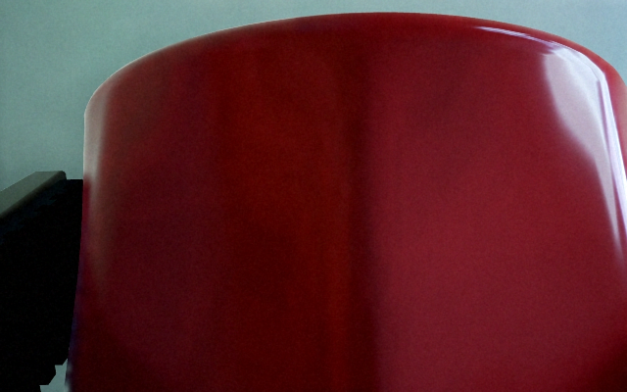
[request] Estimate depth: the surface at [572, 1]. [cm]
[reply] Depth: 20.6 cm.
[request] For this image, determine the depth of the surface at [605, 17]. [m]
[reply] About 0.216 m from the camera.
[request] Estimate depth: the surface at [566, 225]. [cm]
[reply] The surface at [566, 225] sits about 5.9 cm away.
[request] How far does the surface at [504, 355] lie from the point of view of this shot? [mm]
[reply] The camera is 53 mm from the surface at [504, 355].
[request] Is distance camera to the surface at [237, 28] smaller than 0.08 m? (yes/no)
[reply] yes
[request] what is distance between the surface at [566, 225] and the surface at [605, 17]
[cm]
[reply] Looks like 18.2 cm.
